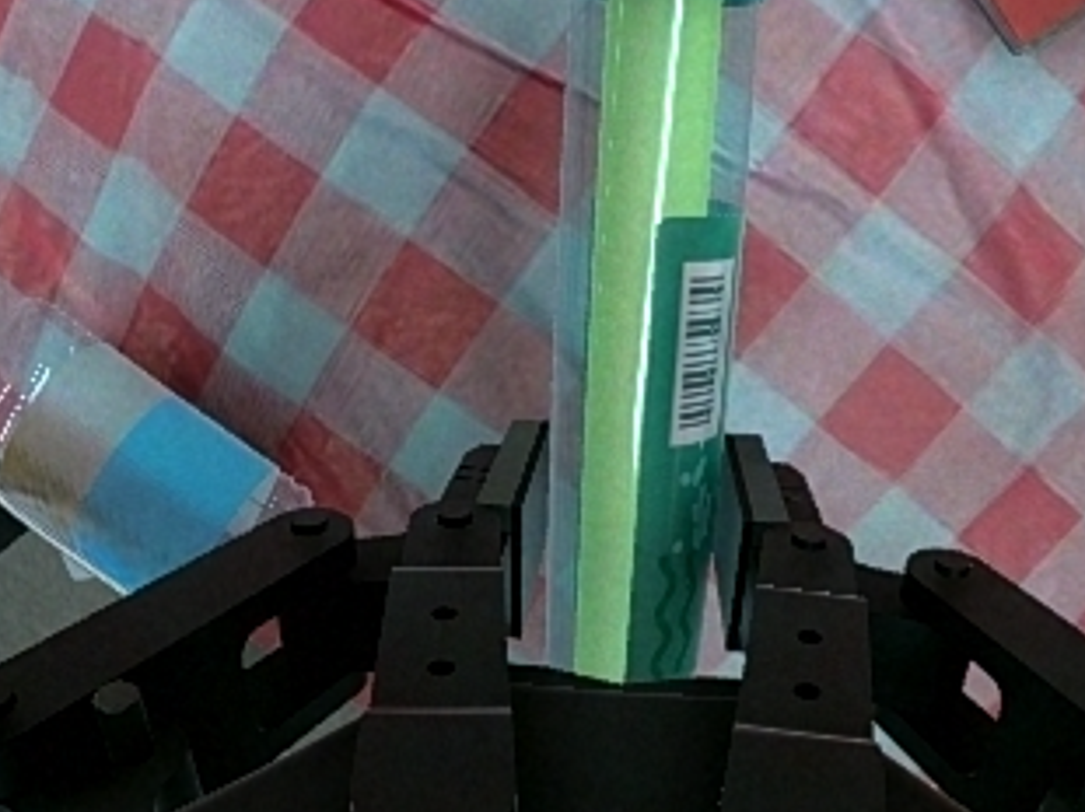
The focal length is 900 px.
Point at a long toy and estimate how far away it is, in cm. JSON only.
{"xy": [642, 47], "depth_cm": 11.7}
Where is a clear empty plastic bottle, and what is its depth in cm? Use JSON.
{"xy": [29, 372], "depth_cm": 20.9}
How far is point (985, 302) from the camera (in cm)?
24.4
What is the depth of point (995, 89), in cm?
22.4
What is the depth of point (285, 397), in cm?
25.9
